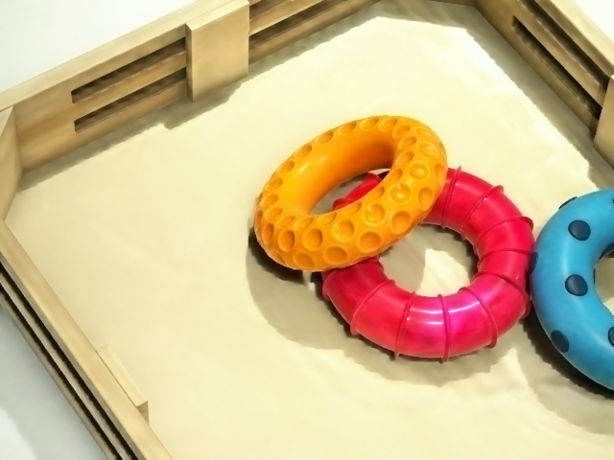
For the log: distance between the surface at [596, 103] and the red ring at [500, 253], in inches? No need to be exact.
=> 4
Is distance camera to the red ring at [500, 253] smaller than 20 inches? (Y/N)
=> N
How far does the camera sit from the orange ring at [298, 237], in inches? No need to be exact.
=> 31
